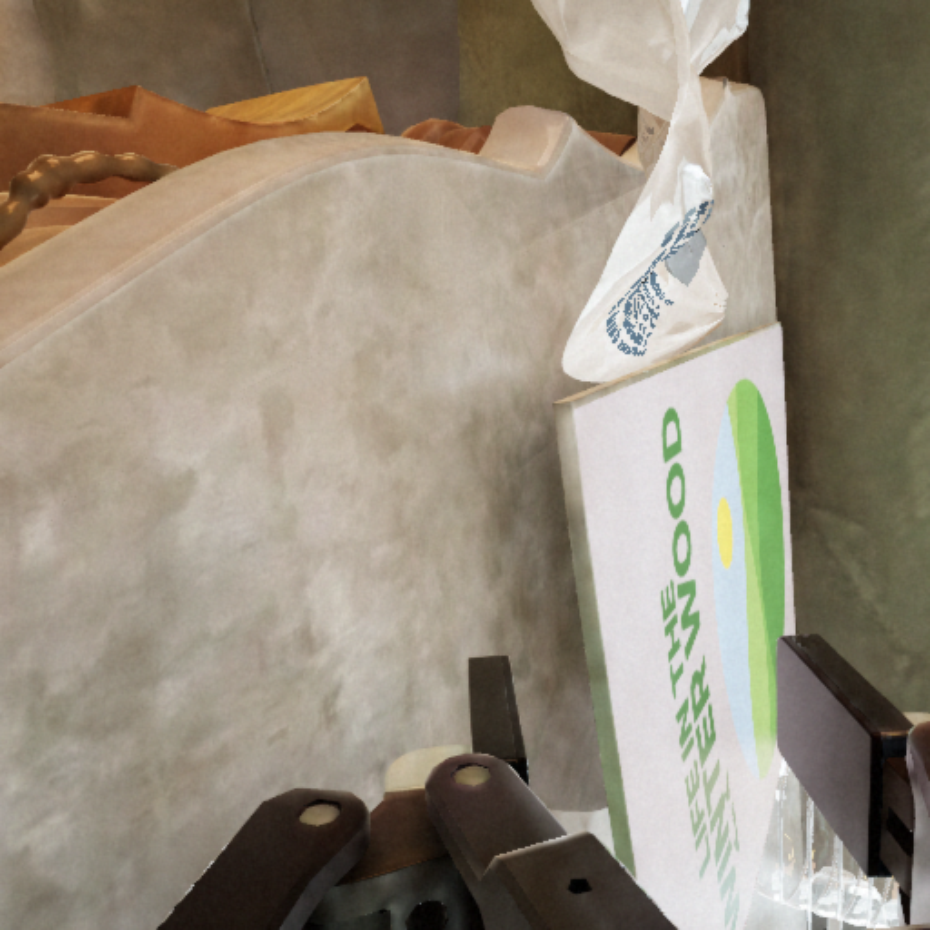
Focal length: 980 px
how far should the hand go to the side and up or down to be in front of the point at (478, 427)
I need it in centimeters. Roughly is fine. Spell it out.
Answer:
left by three centimetres, then up by four centimetres
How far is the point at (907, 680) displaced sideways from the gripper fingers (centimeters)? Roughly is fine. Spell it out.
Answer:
right by seventeen centimetres
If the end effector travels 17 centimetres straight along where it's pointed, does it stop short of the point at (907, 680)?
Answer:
yes
